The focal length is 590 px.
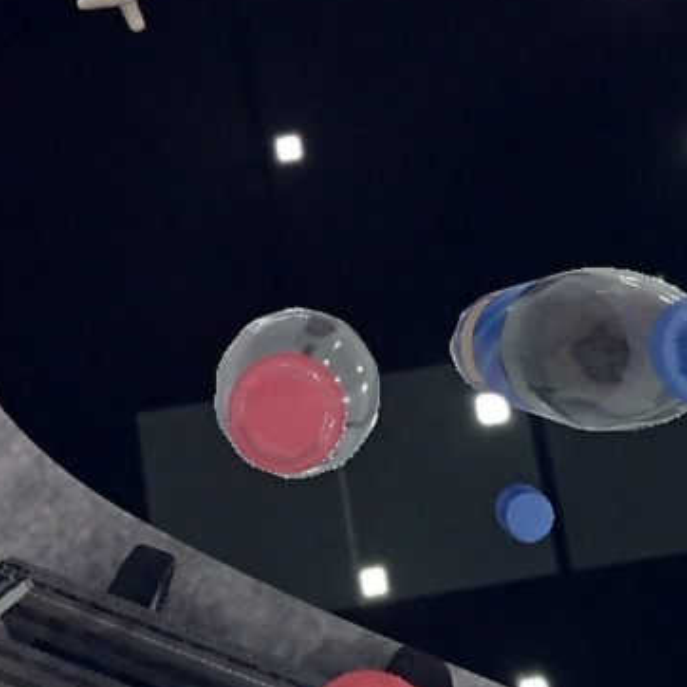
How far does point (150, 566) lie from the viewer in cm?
64.2

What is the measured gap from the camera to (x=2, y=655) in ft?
1.337

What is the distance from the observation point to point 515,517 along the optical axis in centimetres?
36.9

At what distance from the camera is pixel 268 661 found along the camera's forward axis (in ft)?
1.684

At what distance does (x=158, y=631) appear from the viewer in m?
0.501

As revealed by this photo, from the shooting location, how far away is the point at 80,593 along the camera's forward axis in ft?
1.640

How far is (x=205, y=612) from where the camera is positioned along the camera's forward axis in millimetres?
758

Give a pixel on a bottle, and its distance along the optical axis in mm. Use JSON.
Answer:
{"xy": [321, 371], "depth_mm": 160}
